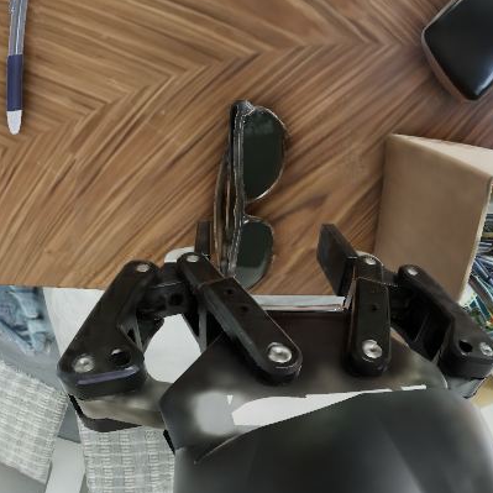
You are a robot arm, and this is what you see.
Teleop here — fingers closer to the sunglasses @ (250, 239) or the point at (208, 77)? the sunglasses @ (250, 239)
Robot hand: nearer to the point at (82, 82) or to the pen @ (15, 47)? the point at (82, 82)
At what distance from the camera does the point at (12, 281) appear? around 253 millimetres
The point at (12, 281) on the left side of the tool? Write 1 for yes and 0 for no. 1
